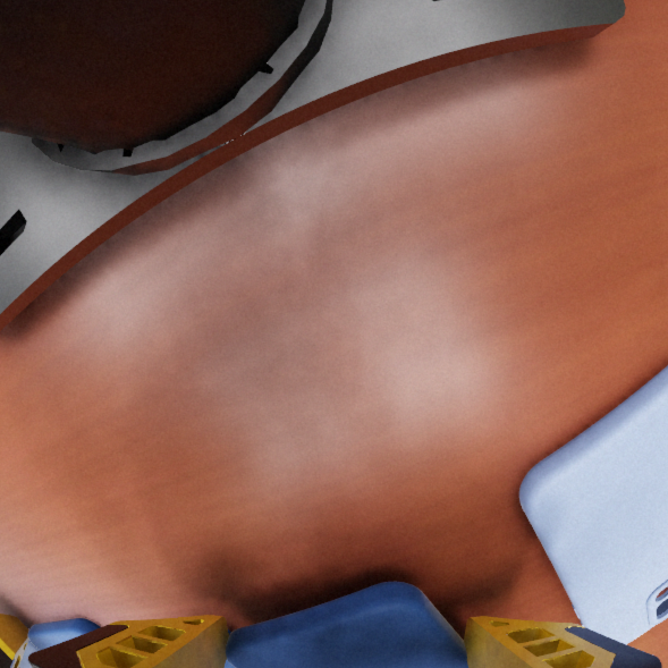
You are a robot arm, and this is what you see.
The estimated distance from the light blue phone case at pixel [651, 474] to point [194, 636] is 5.6 in.
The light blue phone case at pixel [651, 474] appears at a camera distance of 3.5 in.
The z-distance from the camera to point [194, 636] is 3.2 in.
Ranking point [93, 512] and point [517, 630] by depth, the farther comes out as point [93, 512].
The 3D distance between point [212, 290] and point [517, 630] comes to 4.8 in.
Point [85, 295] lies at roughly 3.6 in from the camera.
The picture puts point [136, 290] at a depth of 3.6 in.
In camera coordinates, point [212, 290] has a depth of 3.6 in.
